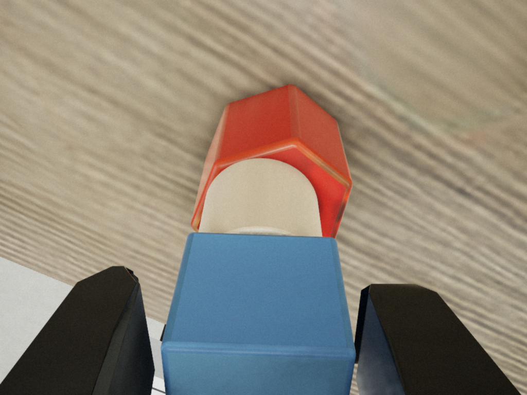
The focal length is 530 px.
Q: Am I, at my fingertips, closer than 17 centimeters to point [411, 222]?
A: Yes.
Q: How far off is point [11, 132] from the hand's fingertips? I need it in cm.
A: About 11.4 centimeters.
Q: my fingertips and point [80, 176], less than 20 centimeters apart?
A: Yes.
